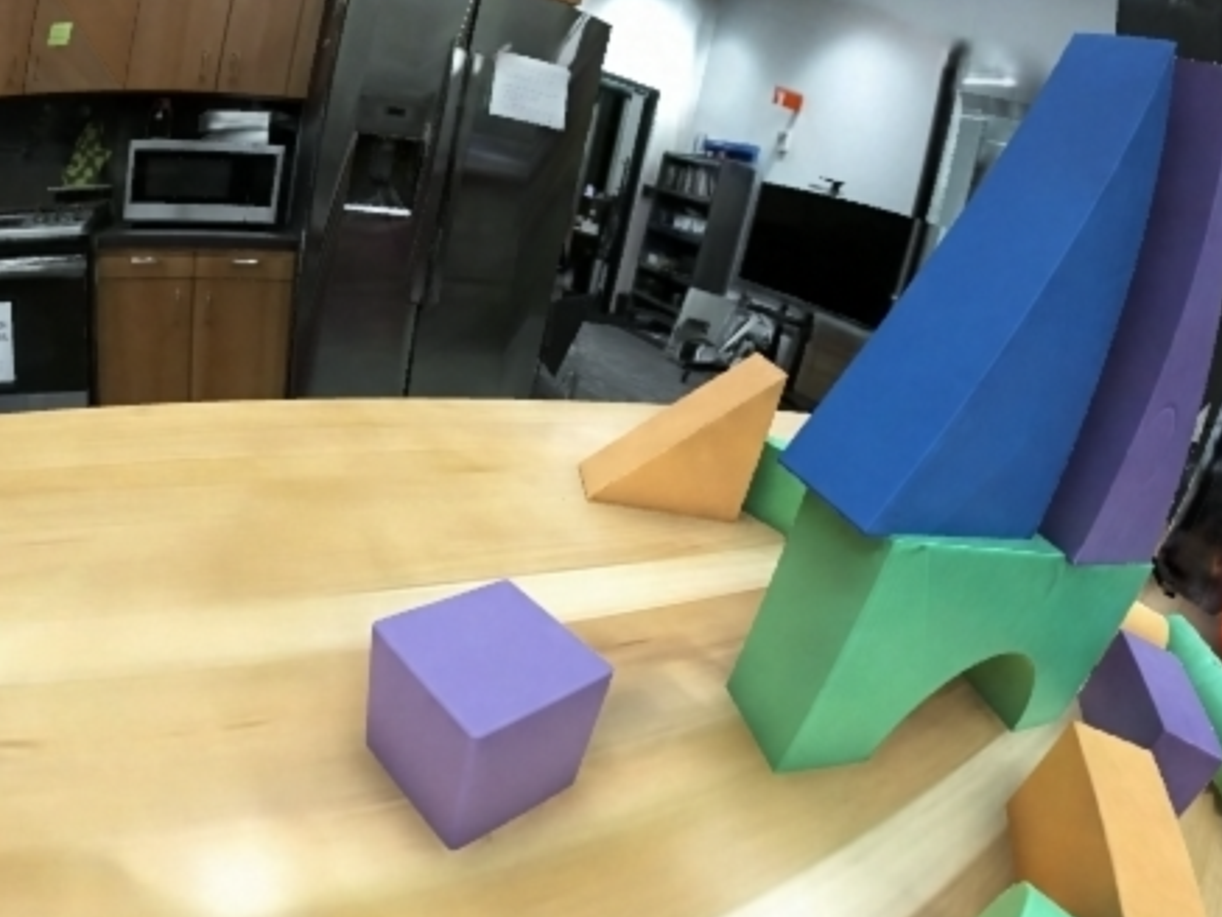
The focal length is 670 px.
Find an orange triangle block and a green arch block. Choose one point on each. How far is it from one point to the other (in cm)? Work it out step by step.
Orange triangle block: at (703, 451), depth ≈ 28.0 cm
Green arch block: at (1036, 630), depth ≈ 15.9 cm
Offset in the image plane ≈ 10.1 cm
Depth offset = 28.0 - 15.9 = 12.1 cm
Distance = √(offset in the image plane² + depth offset²) = √(10.1² + 12.1²) = 15.8 cm
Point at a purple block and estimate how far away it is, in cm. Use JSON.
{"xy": [448, 700], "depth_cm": 11.9}
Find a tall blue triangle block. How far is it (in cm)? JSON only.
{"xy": [957, 348], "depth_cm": 12.3}
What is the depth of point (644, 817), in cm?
14.5
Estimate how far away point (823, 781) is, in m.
0.162
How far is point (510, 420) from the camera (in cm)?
36.3
